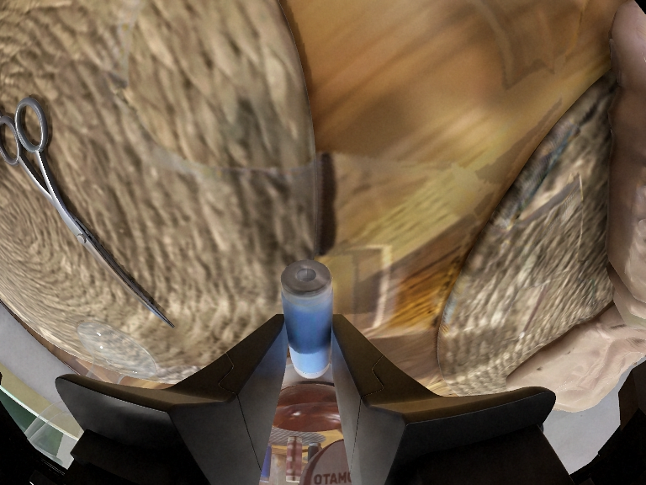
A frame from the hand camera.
the depth at the light blue thread spool @ (302, 318)?
[1] 8.4 centimetres
[2] 41.9 centimetres
[3] 14.4 centimetres
[4] 24.6 centimetres
Answer: [1] 8.4 centimetres
What's the z-distance of the clear glass @ (108, 348) from the camera?
[1] 26.2 centimetres
[2] 14.4 centimetres
Answer: [2] 14.4 centimetres
Is the spot at pixel (449, 7) or the long silver scissors @ (49, 193) the nearer one?
[1] the spot at pixel (449, 7)
[2] the long silver scissors @ (49, 193)
Answer: [1] the spot at pixel (449, 7)
